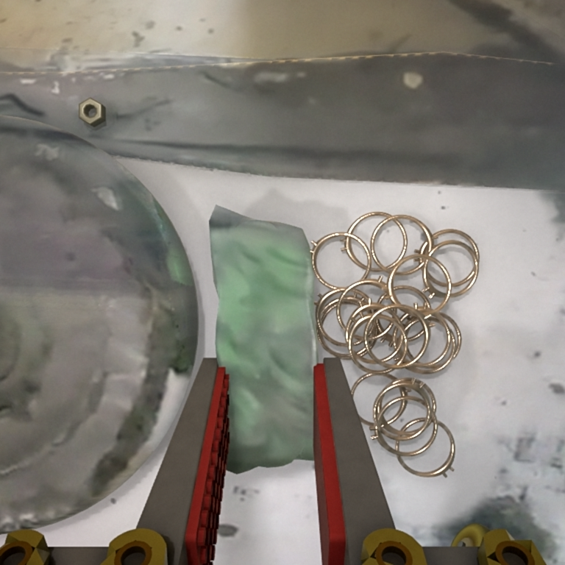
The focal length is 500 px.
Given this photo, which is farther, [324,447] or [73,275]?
[73,275]

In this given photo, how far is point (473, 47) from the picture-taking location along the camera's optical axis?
16.5 centimetres

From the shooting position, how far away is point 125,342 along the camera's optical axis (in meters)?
0.147

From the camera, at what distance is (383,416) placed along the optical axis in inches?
6.34

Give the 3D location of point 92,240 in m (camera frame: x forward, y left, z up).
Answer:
(0.146, 0.055, 0.012)

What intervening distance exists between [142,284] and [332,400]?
6.4 cm

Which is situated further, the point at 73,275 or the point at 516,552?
the point at 73,275

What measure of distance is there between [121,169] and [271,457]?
9.5cm

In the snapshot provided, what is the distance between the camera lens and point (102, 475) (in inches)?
5.86

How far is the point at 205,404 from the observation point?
123 millimetres

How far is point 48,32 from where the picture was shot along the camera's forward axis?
0.165 meters

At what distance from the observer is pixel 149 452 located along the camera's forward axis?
0.153m

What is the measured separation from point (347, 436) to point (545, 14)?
0.157 metres

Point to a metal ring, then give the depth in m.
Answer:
(352,332), 0.150 m

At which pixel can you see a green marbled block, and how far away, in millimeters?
(258, 287), 140 millimeters

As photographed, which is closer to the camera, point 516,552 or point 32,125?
point 516,552

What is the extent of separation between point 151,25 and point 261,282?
97 millimetres

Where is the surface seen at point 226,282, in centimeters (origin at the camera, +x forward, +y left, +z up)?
(13.9, 1.5, 0.0)

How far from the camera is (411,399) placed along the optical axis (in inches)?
6.22
